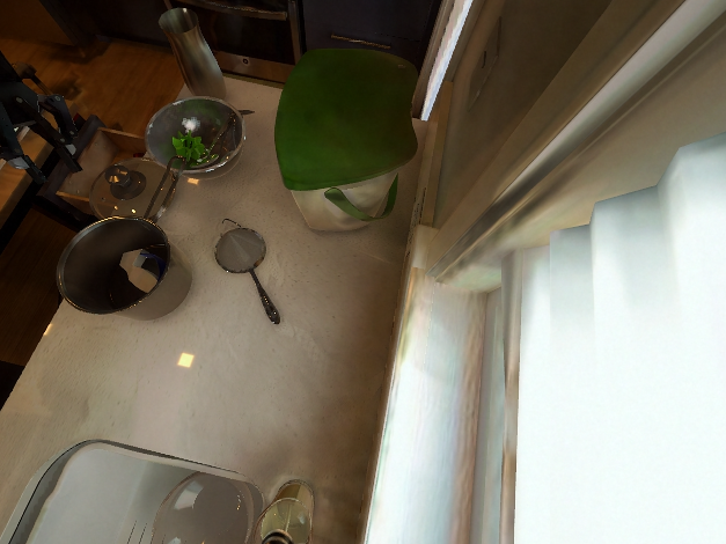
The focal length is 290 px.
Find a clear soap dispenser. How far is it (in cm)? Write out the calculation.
Location: (283, 531)
Endpoints: (259, 517), (312, 517)
Span in the image = 312 - 259 = 53 px
True span ≈ 6.6 cm
Distance from the camera = focal length · true span / span in the image = 290 · 6.6 / 53 = 36.1 cm
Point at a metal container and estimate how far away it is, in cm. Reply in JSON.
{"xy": [182, 37], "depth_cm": 56.4}
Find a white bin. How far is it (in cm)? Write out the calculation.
Location: (346, 175)
Endpoints: (274, 140), (416, 140)
Span in the image = 416 - 274 = 142 px
True span ≈ 20.4 cm
Distance from the camera = focal length · true span / span in the image = 290 · 20.4 / 142 = 41.7 cm
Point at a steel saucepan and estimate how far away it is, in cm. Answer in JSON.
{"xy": [94, 289], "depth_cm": 51.3}
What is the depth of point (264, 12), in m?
1.472
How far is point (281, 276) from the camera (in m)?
0.581
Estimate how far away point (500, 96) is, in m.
0.325
